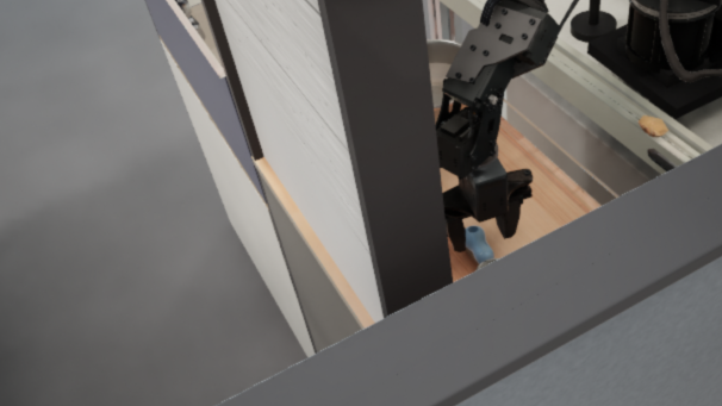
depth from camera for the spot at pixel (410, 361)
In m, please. Approx. 0.43 m
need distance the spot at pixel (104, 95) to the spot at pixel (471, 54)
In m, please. Approx. 1.51 m
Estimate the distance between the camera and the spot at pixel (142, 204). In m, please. Approx. 1.64 m
